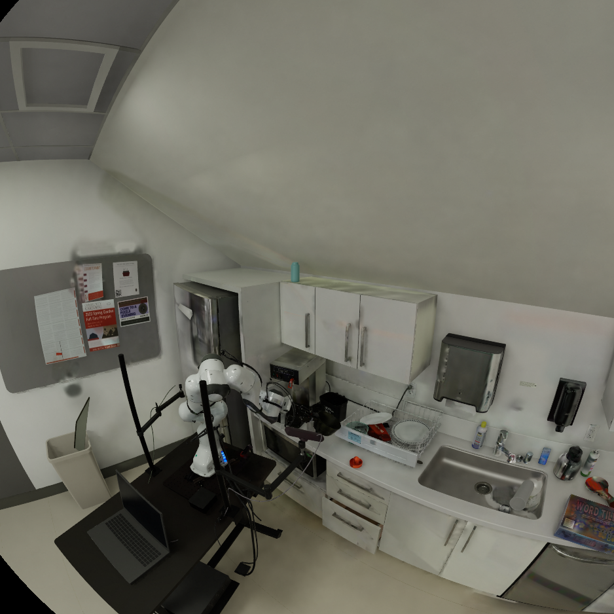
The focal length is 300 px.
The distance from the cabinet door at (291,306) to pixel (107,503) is 1.70 meters.
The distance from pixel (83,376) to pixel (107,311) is 0.60 meters.
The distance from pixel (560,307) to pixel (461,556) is 1.50 meters.
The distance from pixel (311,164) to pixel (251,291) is 1.10 meters.
